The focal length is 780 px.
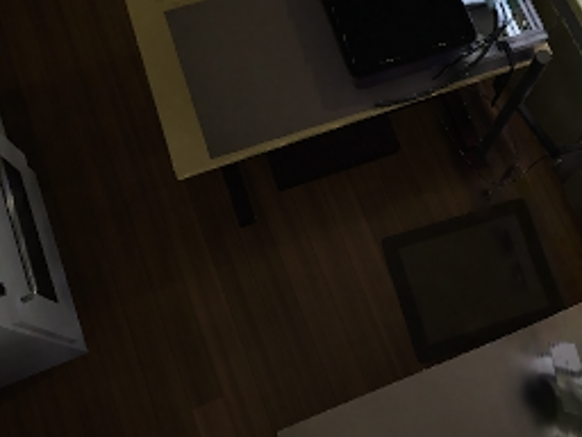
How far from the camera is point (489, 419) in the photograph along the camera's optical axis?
206.0cm

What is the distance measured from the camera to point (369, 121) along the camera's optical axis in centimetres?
301.6

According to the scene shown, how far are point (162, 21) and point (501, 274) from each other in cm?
164.2

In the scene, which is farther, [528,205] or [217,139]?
[528,205]

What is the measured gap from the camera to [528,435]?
2046 millimetres

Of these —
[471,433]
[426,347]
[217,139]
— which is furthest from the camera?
[426,347]

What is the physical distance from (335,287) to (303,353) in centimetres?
27.6

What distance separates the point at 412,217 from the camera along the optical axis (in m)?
3.147

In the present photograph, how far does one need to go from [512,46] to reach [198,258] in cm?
150.4

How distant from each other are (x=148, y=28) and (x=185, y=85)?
0.220 meters

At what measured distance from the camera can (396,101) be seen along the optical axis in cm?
226.1

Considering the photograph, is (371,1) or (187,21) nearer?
(371,1)

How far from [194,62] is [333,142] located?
834 mm

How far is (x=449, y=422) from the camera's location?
2.063m

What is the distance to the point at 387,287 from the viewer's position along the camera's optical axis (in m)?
3.082

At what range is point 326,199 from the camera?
10.430 feet

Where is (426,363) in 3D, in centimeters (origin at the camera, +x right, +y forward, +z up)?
(52.0, 300.8, -55.0)

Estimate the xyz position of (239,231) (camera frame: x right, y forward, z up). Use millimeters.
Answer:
(-201, 3160, -46)

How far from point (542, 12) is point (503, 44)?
1.603 feet

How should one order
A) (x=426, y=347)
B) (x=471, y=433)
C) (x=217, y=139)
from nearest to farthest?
1. (x=471, y=433)
2. (x=217, y=139)
3. (x=426, y=347)

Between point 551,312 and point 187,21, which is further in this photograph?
point 551,312

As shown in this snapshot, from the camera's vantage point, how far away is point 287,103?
2280 mm

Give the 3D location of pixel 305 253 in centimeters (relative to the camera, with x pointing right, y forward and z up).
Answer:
(6.1, 312.8, -13.7)
